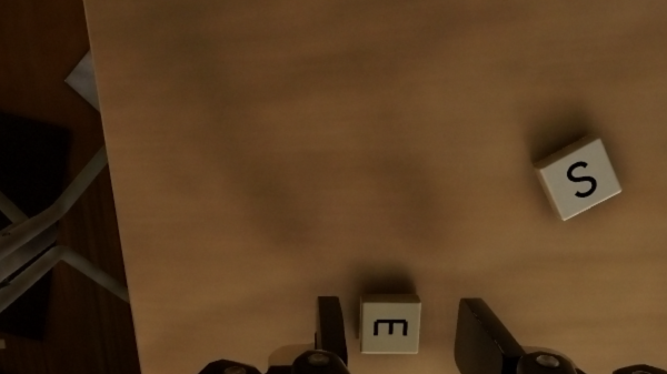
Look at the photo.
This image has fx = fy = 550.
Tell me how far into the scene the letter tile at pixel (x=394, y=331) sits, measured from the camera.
I'd say 7.1 inches.
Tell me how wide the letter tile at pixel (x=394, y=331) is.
Approximately 0.8 inches.
